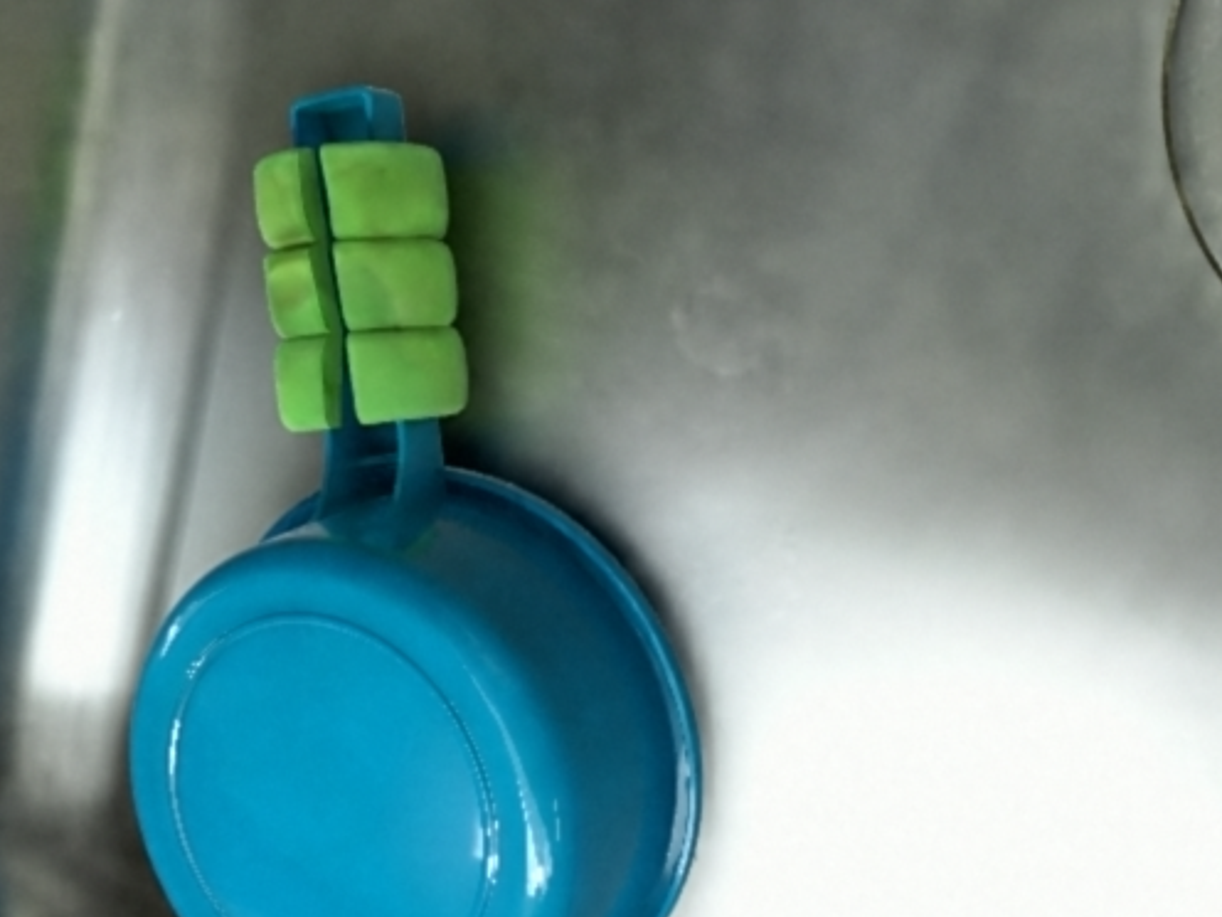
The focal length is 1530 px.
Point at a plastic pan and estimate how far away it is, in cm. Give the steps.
Location: (333, 723)
Opposite edges: (135, 694), (544, 500)
Size in pixels = sqrt((544 - 135)**2 + (694 - 500)**2) = 453 px
Real size ~ 9.0 cm
Distance = focal length * real size / size in pixels = 1530 * 9.0 / 453 = 30.4 cm
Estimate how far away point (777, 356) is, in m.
0.28
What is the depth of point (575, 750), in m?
0.27
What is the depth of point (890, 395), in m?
0.28
